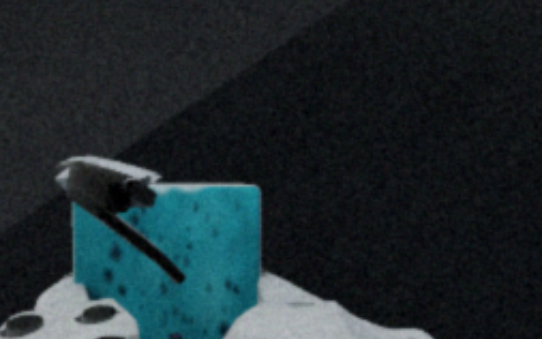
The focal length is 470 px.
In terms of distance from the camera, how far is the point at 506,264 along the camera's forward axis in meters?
0.266

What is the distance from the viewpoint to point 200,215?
120 millimetres

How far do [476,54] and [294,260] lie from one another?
0.256 m

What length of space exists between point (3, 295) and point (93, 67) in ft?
3.503

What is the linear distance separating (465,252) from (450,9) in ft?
0.913

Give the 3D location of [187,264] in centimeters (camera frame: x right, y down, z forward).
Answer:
(-2.2, 2.5, 11.9)

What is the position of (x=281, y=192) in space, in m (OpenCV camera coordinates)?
(0.005, 0.014, 0.296)

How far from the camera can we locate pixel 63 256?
25.2 centimetres

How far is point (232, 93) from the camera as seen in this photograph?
14.46 inches

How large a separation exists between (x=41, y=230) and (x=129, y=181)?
0.281 m

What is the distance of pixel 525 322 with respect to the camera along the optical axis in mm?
242

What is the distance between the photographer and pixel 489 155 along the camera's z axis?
0.327 metres

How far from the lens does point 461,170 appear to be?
1.038 ft

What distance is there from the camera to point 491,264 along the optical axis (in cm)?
26.6

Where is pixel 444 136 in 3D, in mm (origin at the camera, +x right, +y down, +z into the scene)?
(113, -21, 339)

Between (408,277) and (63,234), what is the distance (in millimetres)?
193

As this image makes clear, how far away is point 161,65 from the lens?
1.209m
